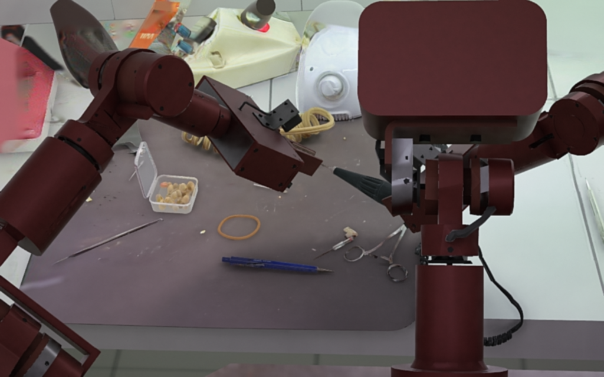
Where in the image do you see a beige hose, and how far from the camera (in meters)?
(295, 131), 1.501 meters

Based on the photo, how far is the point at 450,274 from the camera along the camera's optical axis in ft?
2.155

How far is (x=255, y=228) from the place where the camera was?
4.760 feet

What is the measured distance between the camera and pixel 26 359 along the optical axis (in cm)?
101.5

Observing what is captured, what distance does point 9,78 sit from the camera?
169.4cm

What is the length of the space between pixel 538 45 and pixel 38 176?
1.800ft

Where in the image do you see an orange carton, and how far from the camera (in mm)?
(143,37), 1706 mm

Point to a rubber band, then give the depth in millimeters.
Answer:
(252, 233), 1440 millimeters

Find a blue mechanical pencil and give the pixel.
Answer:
(251, 263)

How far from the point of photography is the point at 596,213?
1.425 metres

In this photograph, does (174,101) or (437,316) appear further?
(174,101)

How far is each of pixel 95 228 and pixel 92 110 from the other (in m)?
0.399

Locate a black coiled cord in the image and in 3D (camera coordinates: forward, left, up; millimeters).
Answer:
[506,337], at (1311, -234, -170)

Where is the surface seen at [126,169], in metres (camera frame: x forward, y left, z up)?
(1.550, 0.237, 0.026)

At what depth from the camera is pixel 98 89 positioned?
113.2 cm

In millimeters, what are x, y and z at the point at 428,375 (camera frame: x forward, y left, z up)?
(642, -71, -105)

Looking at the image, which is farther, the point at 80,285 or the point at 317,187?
the point at 317,187

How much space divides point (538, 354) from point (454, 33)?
776 millimetres

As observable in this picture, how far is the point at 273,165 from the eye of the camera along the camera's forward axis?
4.029 feet

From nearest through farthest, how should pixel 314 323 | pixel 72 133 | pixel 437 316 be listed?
pixel 437 316, pixel 72 133, pixel 314 323

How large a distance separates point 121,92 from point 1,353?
273 mm

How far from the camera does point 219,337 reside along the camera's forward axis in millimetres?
1381

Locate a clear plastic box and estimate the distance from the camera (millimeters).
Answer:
(146, 173), 1479 millimeters
